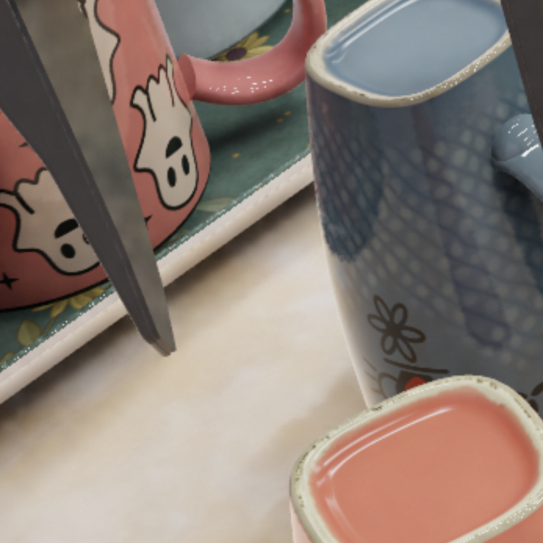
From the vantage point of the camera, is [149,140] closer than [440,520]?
No

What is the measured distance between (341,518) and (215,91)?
25.5cm

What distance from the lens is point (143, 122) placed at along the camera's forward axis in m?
0.663

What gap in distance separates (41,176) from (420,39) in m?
0.125

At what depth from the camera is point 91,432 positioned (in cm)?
64.0

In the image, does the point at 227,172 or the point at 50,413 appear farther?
the point at 227,172

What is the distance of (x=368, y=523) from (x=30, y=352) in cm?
20.2

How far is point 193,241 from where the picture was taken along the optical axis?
0.655m

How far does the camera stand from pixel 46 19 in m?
0.483

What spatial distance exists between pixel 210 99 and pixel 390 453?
0.243 meters

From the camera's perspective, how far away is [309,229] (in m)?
0.678

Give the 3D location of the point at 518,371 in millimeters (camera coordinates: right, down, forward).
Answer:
(51, 21, 567)

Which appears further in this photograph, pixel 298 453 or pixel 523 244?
pixel 298 453

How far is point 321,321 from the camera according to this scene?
0.646m

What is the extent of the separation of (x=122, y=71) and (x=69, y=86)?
6.79 inches

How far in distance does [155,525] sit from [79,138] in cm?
15.4

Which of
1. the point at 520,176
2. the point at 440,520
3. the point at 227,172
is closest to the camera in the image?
the point at 440,520

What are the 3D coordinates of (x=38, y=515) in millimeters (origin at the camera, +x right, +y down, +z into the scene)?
(-53, 55, 622)

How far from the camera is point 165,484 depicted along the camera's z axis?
2.023 ft

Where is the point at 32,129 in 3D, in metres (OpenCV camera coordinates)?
(-0.041, -0.024, 0.471)

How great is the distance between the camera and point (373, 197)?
1.825ft

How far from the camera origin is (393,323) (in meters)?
0.570

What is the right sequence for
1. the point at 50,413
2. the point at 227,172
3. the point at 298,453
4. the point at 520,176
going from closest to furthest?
1. the point at 520,176
2. the point at 298,453
3. the point at 50,413
4. the point at 227,172
